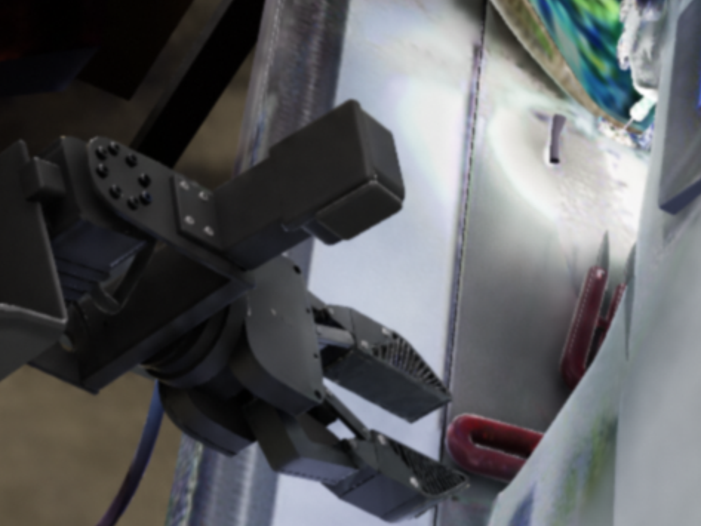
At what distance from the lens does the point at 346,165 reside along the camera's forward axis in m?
0.891

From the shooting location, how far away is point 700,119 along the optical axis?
1028 millimetres

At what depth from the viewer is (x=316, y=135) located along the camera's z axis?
90.8 centimetres

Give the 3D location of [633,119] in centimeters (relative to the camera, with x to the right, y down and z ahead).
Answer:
(16.2, -8.2, 130.3)

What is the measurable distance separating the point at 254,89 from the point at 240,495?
0.946 ft

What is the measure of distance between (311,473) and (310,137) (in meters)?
0.161

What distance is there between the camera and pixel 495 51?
4.338ft

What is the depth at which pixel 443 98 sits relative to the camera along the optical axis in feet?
4.191

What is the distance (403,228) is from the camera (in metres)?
1.199

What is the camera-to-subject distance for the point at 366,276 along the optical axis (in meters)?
1.165

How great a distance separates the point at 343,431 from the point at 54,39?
0.719 m

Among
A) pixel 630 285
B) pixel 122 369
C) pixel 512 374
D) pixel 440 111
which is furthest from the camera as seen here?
pixel 440 111

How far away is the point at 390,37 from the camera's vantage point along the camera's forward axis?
1.287 metres

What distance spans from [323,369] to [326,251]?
0.125 metres

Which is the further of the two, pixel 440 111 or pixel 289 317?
pixel 440 111

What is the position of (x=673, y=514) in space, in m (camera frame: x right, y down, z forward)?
(0.128, 0.100, 0.898)

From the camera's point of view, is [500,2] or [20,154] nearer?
[20,154]
